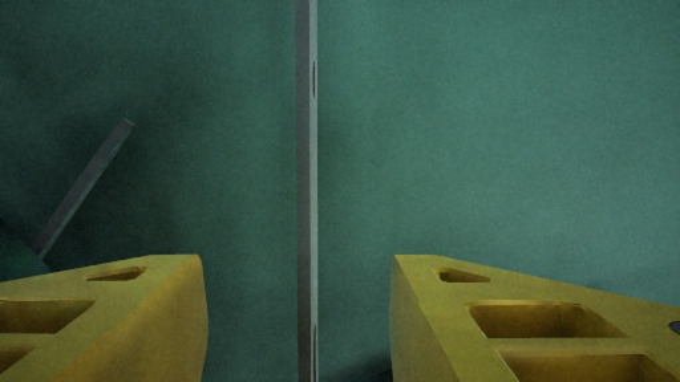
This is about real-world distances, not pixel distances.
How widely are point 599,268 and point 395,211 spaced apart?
39 mm

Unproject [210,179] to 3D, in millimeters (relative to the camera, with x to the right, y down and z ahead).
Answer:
(-23, -2, 117)

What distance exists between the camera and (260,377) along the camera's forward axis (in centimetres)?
13.1

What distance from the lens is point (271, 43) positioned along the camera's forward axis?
0.359 feet

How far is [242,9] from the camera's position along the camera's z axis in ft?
0.354

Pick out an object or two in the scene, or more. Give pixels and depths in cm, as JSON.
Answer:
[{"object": "grey bracket", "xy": [310, 158], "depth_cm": 8.4}]

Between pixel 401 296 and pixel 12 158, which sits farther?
pixel 12 158

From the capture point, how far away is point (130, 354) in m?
0.060

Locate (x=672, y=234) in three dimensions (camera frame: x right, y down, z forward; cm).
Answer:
(5.9, 0.8, 11.9)

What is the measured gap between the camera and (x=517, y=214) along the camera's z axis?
119mm

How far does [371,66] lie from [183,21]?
0.031 metres

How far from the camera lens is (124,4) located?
0.354ft

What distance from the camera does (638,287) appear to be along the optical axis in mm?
123

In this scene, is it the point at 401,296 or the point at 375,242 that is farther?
the point at 375,242

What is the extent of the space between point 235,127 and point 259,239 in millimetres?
21

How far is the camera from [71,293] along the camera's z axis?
6.5cm
